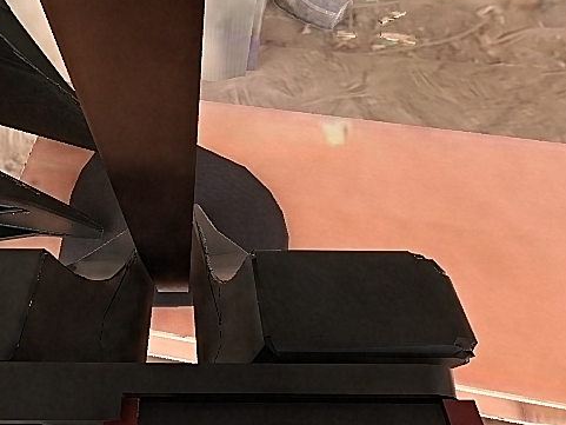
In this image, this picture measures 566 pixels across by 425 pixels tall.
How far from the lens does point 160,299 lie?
14.9 centimetres

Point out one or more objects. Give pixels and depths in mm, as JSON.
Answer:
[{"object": "plastic bottle", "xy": [326, 13], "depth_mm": 466}]

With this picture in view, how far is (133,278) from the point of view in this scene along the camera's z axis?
8.5 cm

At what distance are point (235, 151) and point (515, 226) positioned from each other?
0.14 metres

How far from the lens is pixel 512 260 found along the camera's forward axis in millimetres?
199

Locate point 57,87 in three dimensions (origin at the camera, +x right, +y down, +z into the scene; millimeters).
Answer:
(-95, -51, 133)

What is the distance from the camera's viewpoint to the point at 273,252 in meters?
0.04

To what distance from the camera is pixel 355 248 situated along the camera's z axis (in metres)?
0.18

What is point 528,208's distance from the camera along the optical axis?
0.21m

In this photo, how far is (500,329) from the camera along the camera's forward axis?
0.18 meters

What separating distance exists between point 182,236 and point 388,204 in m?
0.14

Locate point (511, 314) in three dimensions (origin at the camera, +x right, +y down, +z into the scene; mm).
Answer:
(87, 44, 187)

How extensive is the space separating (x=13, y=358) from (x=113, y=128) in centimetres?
2.6

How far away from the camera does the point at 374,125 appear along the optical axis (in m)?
0.22
